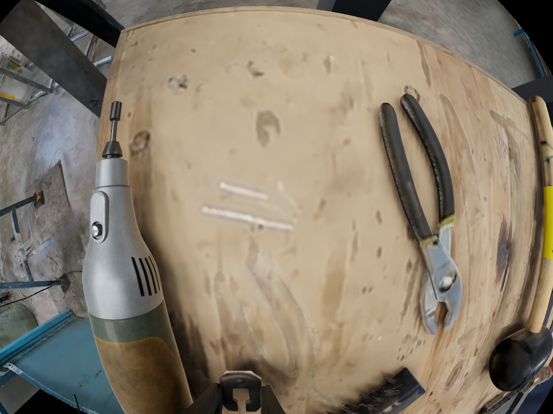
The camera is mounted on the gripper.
> How far forward is the black handled pliers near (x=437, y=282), measured from the fingertips along where the gripper points? Answer in inches.
0.2 inches
> Checking alignment with the black handled pliers: does the arm go left or right?
A) left
B) right
B)
> What's the image-vertical offset of the black handled pliers from the gripper's line in the wrist camera?
A) up by 2.5 inches
B) down by 2.5 inches
A)
